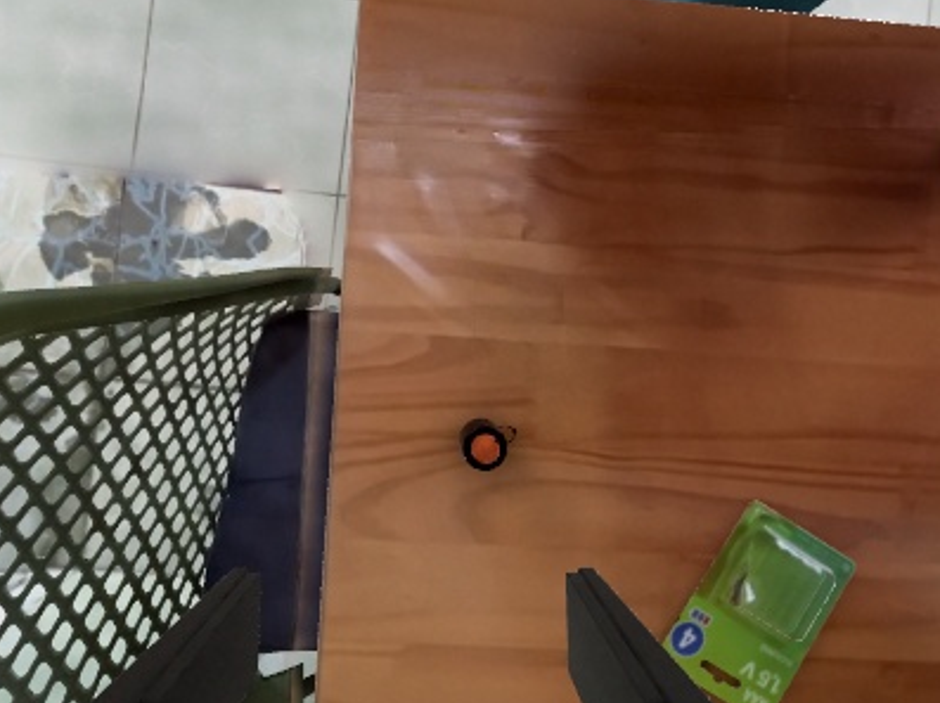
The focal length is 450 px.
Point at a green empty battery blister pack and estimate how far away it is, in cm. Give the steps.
Position in the image: (770, 588)
Endpoints: (709, 691), (807, 532)
Size in pixels = √((807 − 709)² + (691 − 532)²) = 187 px
Actual size ≈ 11.9 cm
Distance from the camera = focal length × actual size / size in pixels = 450 × 11.9 / 187 = 28.6 cm
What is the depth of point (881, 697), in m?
0.295
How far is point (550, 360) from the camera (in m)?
0.285
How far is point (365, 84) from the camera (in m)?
0.281
